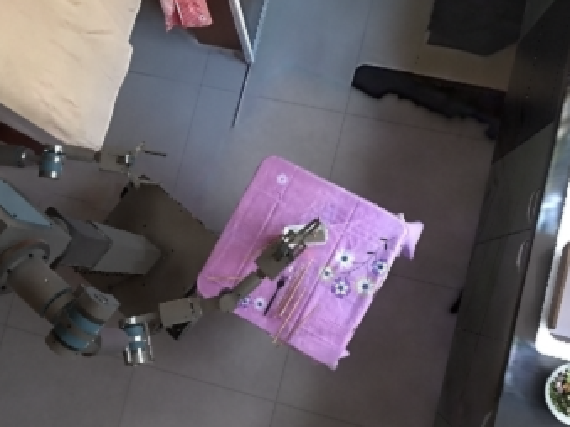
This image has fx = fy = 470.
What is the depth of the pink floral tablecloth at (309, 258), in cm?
179.3
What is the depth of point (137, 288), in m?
2.289
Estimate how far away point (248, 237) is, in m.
1.829
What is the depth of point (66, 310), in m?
1.092
